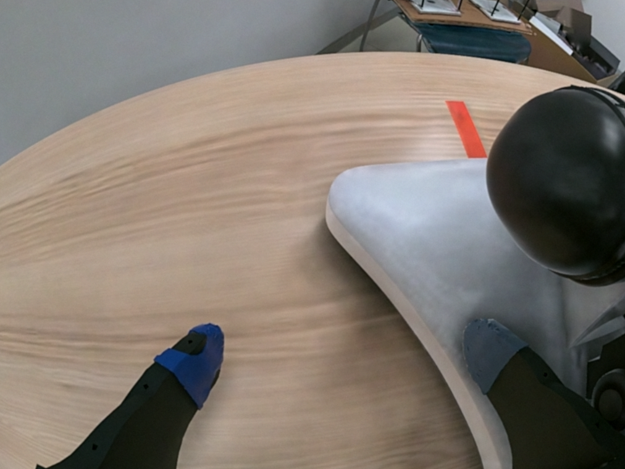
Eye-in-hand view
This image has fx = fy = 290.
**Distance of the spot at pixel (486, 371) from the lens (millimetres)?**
The camera is 90 mm from the spot at pixel (486, 371).

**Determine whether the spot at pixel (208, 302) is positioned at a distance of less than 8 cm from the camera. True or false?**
false

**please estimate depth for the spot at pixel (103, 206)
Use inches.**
It's 8 in away.

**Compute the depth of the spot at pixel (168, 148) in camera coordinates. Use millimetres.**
Estimated at 206 mm.

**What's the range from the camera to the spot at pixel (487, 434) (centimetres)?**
Roughly 10 cm from the viewpoint.

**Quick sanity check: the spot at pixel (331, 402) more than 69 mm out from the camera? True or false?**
true

